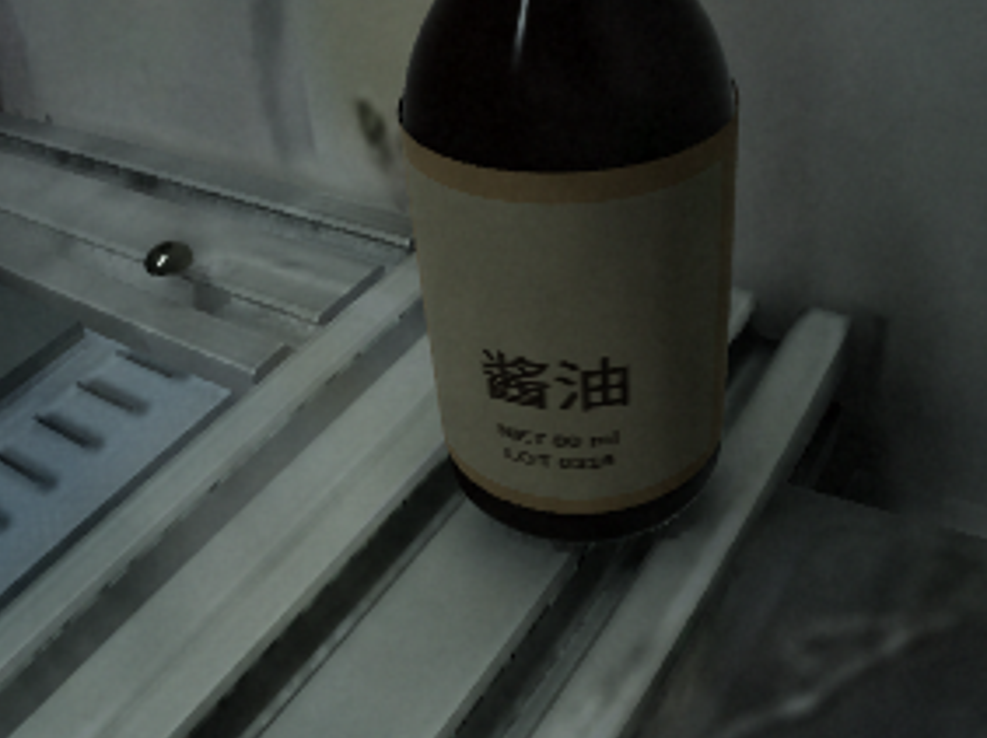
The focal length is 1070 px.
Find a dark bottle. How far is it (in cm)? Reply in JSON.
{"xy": [628, 246], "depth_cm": 11.9}
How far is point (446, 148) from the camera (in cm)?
11.8
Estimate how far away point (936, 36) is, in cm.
16.1
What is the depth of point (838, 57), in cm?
17.1
